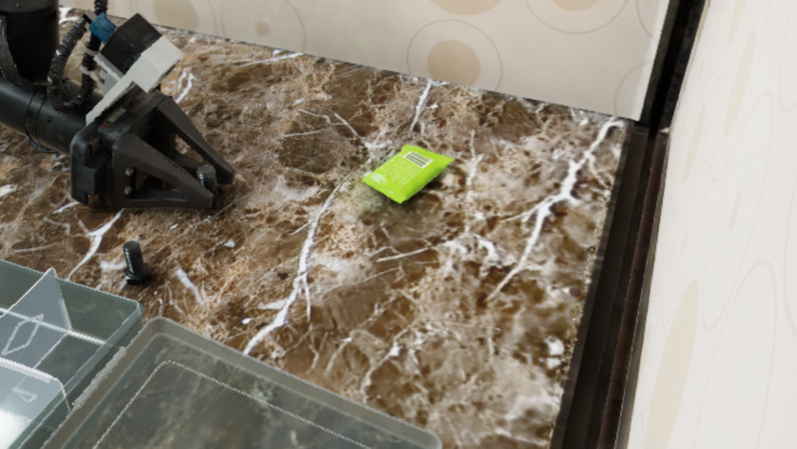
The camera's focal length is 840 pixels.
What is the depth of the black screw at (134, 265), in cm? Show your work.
Physical span ≈ 3.4 cm
Endpoints: (127, 242), (141, 285)
Span in the image = √((141 - 127)² + (285 - 242)²) = 45 px
Distance = focal length · physical span / span in the image = 840 · 3.4 / 45 = 63.5 cm
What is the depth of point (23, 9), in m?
0.60
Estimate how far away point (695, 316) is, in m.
0.40
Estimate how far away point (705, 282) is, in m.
0.40
